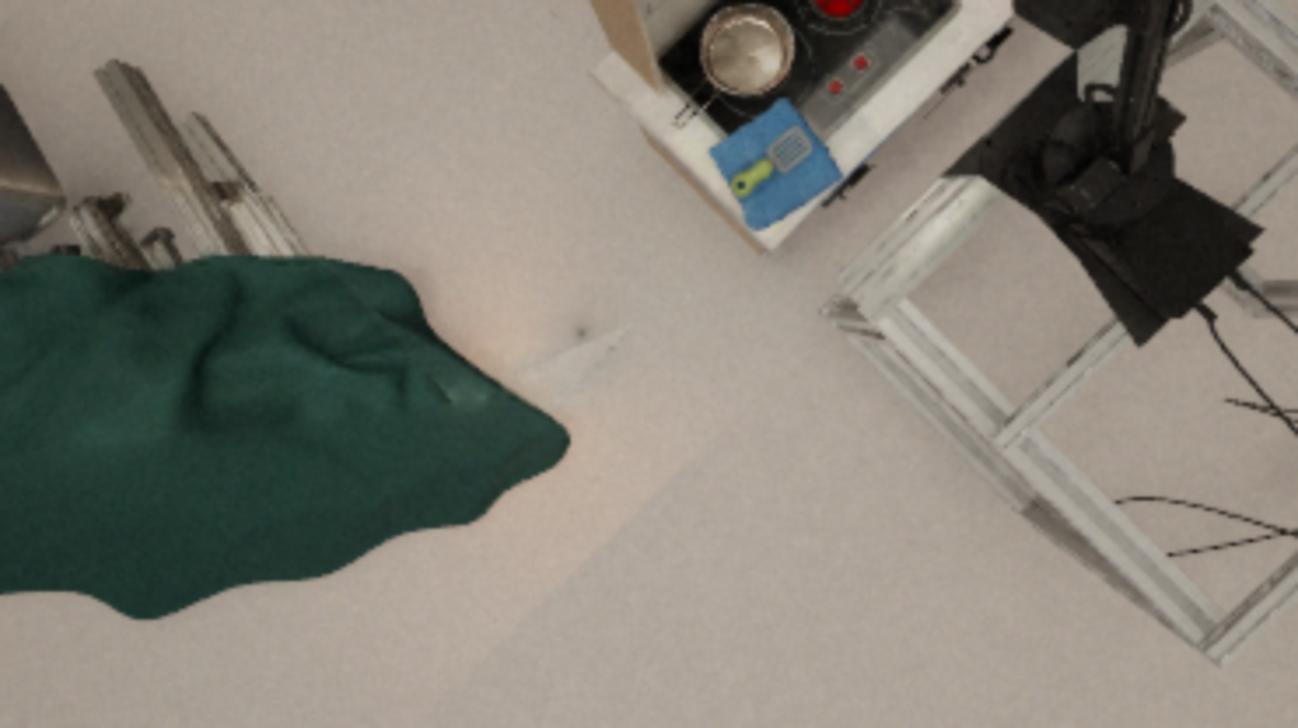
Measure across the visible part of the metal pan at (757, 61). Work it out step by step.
Actual size ≈ 9.9 cm
Edges: (699, 56), (794, 56)
Size in the image = 794 - 699 = 95 px
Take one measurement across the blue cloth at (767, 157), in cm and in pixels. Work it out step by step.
Actual size ≈ 10.3 cm
Edges: (744, 126), (802, 206)
Size in the image = √((802 - 744)² + (206 - 126)²) = 99 px
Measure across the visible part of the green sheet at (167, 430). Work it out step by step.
Actual size ≈ 57.9 cm
Edges: (165, 615), (170, 269)
Size in the image = √((170 - 165)² + (615 - 269)²) = 346 px
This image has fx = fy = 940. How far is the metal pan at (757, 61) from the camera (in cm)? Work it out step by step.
Depth = focal length × actual size / size in the image = 940 × 9.9 / 95 = 98.0 cm
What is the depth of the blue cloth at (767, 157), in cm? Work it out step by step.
Depth = focal length × actual size / size in the image = 940 × 10.3 / 99 = 97.8 cm
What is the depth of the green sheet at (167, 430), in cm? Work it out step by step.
Depth = focal length × actual size / size in the image = 940 × 57.9 / 346 = 157.3 cm
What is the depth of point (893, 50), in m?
0.983
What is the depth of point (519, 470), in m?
1.503
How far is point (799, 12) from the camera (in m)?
0.998
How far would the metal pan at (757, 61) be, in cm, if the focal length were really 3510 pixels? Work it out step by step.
Depth = focal length × actual size / size in the image = 3510 × 9.9 / 95 = 365.8 cm
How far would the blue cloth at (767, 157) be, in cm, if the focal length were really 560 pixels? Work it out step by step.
Depth = focal length × actual size / size in the image = 560 × 10.3 / 99 = 58.3 cm
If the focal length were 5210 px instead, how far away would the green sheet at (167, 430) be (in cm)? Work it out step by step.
Depth = focal length × actual size / size in the image = 5210 × 57.9 / 346 = 871.8 cm
